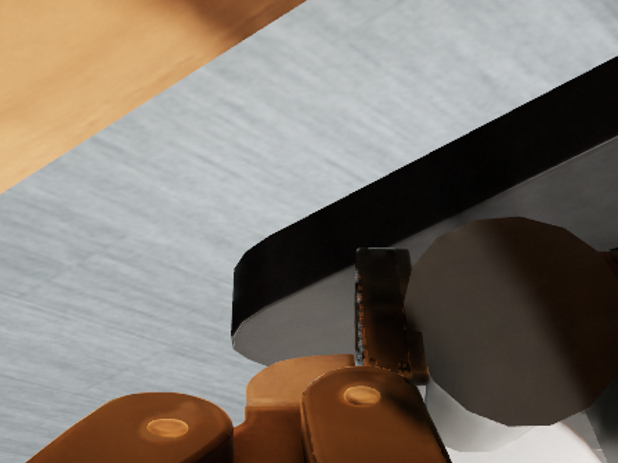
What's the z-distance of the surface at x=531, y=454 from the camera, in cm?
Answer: 18.8
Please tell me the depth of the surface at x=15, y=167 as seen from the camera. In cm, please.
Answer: 20.7
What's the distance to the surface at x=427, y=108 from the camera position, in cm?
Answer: 184.0
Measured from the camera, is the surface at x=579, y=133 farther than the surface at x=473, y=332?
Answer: Yes.
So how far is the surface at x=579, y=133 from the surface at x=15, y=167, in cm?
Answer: 12.7
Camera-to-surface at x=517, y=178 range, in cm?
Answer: 28.0
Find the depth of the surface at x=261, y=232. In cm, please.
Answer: 207.4
